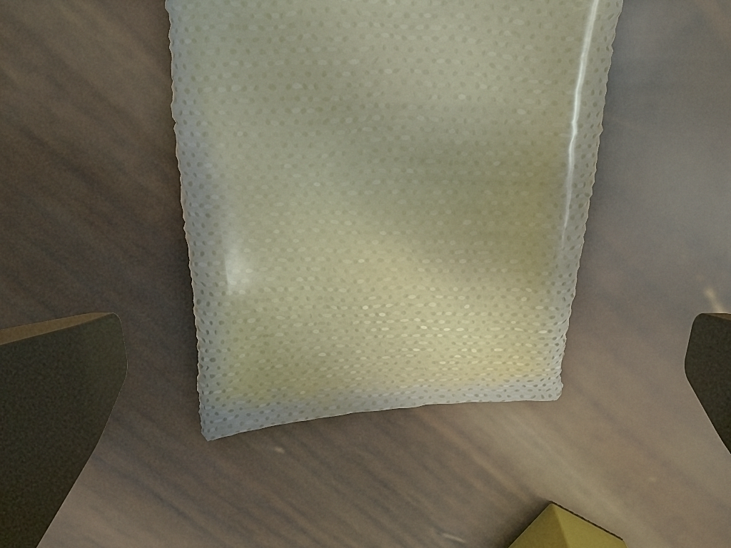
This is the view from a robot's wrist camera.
please estimate depth for point (x=398, y=299)
[centimetres]
Answer: 13.4 centimetres
Camera-to-point (x=78, y=282) range (centimetres)?
Answer: 14.5 centimetres
Please tell me the depth of point (x=303, y=137) as seen from the camera. [centimetres]
Answer: 12.1 centimetres
Tell me the distance between the camera and point (x=553, y=45). [centimetres]
Answer: 11.4 centimetres
distance from camera to point (x=477, y=530) (centimetres)?
Answer: 17.4 centimetres
How far back from the lens is point (x=390, y=524) (centimetres)?
Answer: 17.3 centimetres
In three-dimensional space, how far apart are point (x=477, y=530) and point (x=455, y=530) (centimetres)?
Answer: 0.5 centimetres
